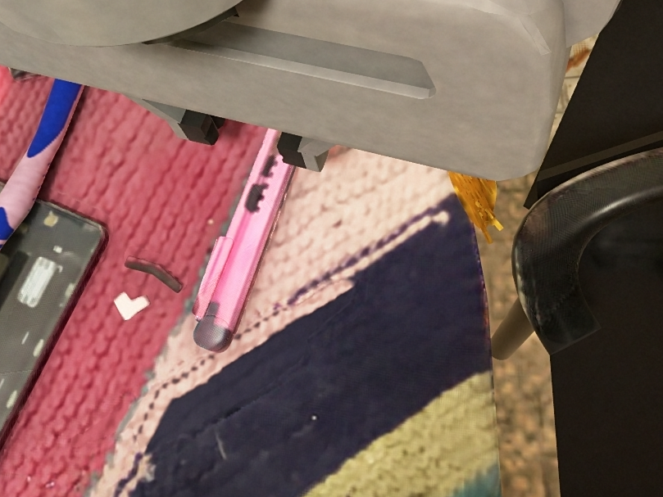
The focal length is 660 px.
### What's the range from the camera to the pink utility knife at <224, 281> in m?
0.258

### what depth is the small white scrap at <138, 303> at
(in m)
0.265

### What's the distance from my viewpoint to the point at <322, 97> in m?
0.170

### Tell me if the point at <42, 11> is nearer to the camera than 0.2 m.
yes

